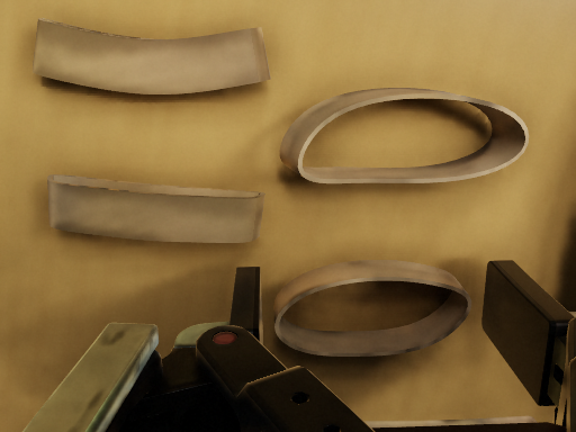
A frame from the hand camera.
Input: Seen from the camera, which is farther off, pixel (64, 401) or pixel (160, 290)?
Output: pixel (160, 290)
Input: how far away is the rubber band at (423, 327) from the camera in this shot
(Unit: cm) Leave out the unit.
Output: 17.3
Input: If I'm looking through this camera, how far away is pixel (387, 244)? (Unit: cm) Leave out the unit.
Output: 17.0
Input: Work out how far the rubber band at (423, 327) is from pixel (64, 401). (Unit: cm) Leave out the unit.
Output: 11.1
